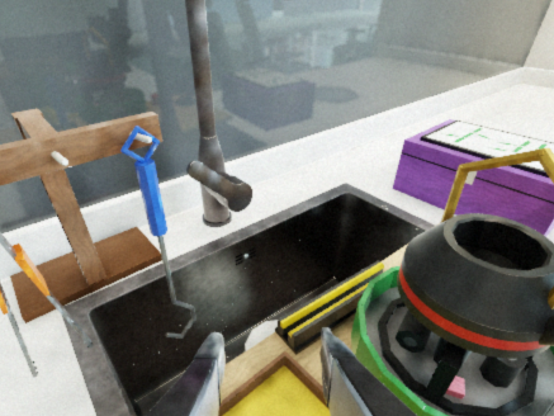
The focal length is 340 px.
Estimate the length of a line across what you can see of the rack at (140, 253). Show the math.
Real size ≈ 21.4 cm
Edge pixels: (11, 112), (94, 291)
Size in the image = √((94 - 11)² + (291 - 112)²) = 197 px
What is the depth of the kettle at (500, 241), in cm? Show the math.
Real size ≈ 11.9 cm
Edge pixels: (486, 159), (520, 357)
Size in the image = √((520 - 486)² + (357 - 159)²) = 201 px
Distance from the camera = focal length · real size / size in the image = 340 · 11.9 / 201 = 20.1 cm
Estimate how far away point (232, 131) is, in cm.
56.2
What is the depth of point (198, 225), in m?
0.531
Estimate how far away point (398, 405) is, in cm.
6.9
